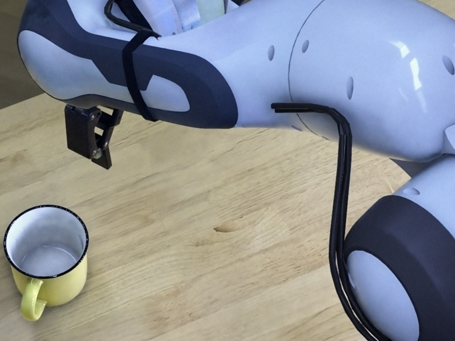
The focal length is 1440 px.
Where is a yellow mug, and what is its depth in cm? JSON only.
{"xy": [52, 238], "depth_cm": 170.1}
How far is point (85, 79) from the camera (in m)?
1.106
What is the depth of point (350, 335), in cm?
166.2
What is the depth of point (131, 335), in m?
1.659
